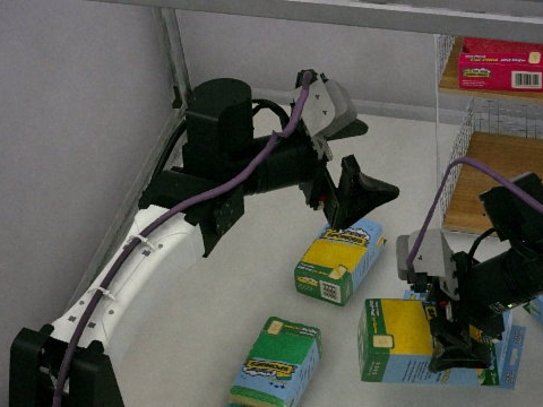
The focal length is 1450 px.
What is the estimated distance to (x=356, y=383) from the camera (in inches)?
69.16

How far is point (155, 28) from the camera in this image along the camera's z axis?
2.148 m

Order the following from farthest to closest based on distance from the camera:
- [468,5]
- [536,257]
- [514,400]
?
[514,400] → [536,257] → [468,5]

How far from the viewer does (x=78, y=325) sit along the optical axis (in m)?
1.267

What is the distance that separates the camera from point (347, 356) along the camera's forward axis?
178.9 cm

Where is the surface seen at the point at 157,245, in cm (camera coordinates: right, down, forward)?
(-10.6, 4.0, 135.2)

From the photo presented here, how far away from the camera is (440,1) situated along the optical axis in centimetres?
67.7

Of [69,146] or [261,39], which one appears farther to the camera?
[261,39]

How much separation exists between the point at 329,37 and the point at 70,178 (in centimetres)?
43.9

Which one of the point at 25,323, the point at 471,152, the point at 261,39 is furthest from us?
the point at 261,39

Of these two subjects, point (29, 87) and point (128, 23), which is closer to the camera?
point (29, 87)

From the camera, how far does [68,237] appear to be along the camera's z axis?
1950mm

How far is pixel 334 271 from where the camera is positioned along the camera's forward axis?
183.2cm

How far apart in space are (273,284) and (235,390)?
8.61 inches

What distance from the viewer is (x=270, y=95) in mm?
2191

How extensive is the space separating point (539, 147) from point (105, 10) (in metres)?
0.622

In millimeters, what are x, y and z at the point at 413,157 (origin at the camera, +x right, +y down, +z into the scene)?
(199, -64, 2036)

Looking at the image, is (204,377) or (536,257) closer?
(536,257)

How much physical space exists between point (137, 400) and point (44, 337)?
1.685 ft

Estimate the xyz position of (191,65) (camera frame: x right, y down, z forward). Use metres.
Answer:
(-0.122, -0.212, 2.217)

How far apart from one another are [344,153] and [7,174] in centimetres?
52.0

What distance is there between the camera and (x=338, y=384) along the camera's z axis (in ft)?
5.770

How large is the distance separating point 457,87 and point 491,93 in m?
0.042
